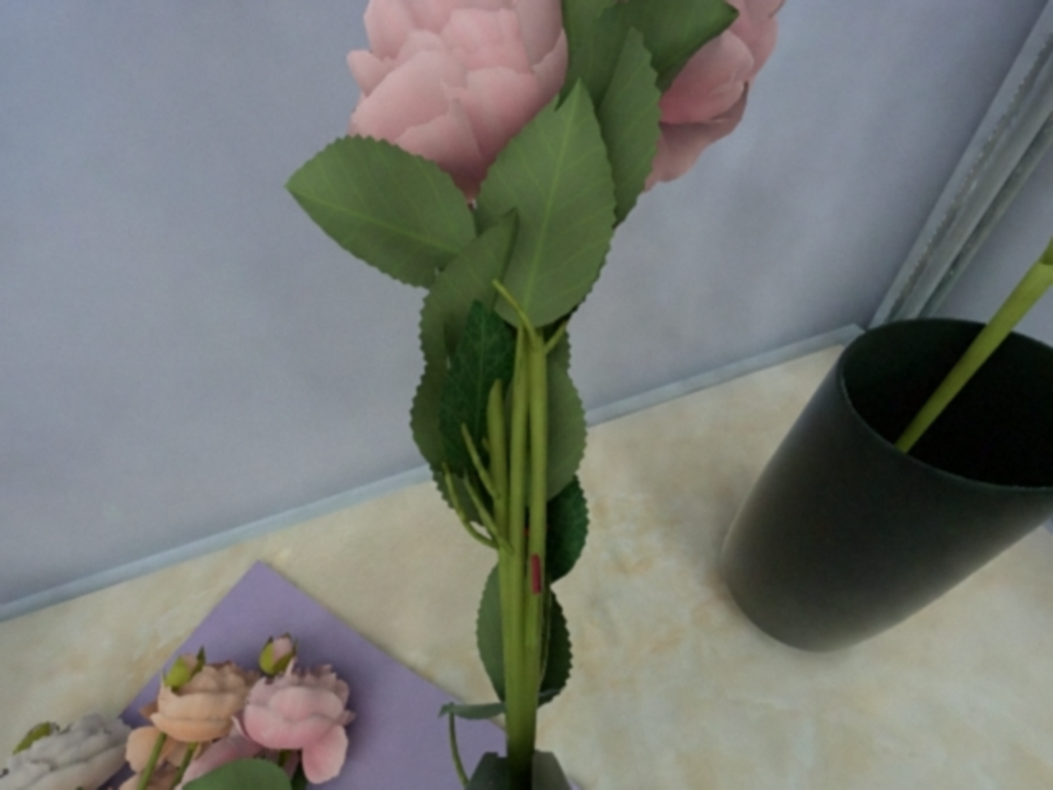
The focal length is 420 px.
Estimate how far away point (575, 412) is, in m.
0.116
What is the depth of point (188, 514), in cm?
40.6
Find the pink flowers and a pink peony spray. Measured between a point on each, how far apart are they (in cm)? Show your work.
Pink flowers: at (283, 743), depth ≈ 26.1 cm
Pink peony spray: at (571, 106), depth ≈ 8.7 cm
Gap across the image ≈ 31.6 cm
Depth gap = 26.1 − 8.7 = 17.4 cm
Total distance = √(gap across the image² + depth gap²) = √(31.6² + 17.4²) = 36.1 cm
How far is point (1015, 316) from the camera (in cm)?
14.3
